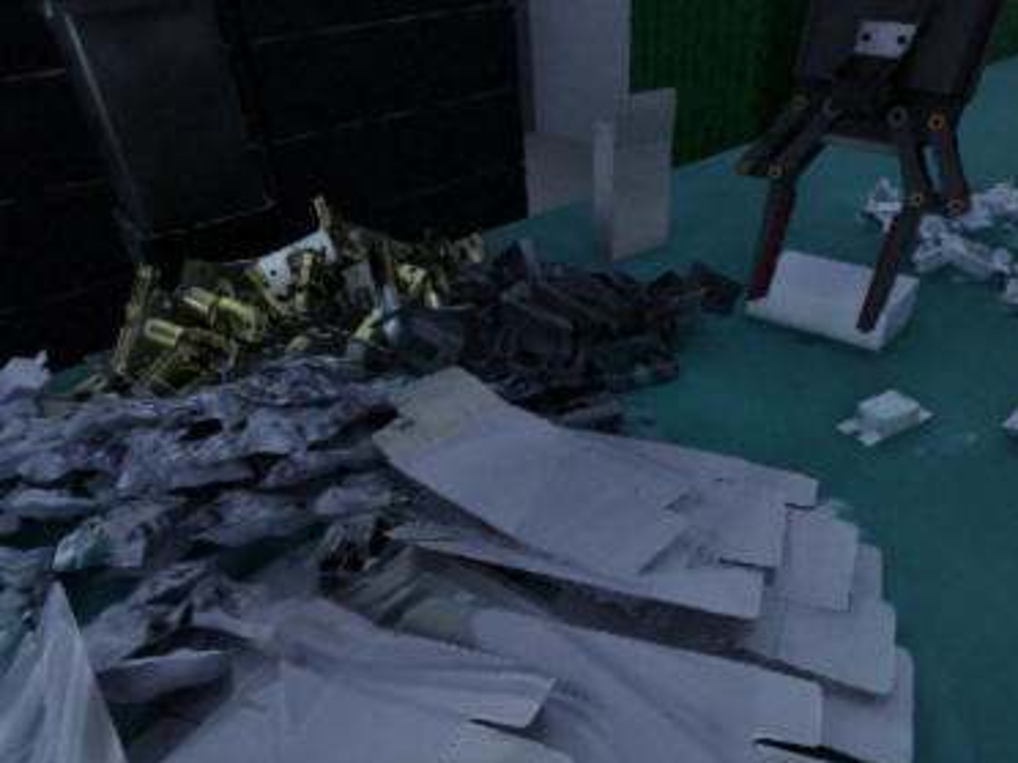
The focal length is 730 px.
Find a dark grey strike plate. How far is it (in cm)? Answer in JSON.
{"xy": [644, 373], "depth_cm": 53.7}
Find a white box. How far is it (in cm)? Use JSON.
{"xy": [622, 195], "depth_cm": 69.7}
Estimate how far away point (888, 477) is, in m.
0.438
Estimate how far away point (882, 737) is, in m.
0.288
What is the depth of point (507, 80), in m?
1.651
